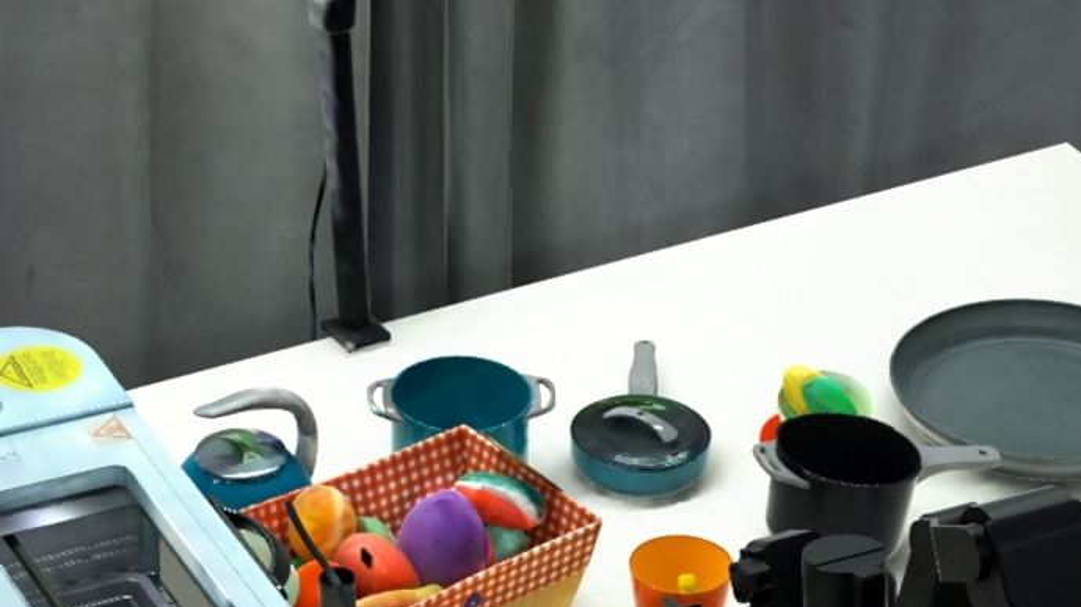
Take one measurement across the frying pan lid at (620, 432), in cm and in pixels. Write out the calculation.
Physical size ≈ 11.4 cm
Edges: (569, 432), (711, 432)
Size in pixels = 711 − 569 = 142 px
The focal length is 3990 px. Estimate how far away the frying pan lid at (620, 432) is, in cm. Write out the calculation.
Depth = focal length × physical size / size in pixels = 3990 × 11.4 / 142 = 320.3 cm
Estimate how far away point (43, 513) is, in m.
2.797
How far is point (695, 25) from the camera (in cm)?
395.0
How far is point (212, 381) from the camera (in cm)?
330.0
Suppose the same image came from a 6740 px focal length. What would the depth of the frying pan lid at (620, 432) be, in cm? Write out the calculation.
Depth = focal length × physical size / size in pixels = 6740 × 11.4 / 142 = 541.1 cm
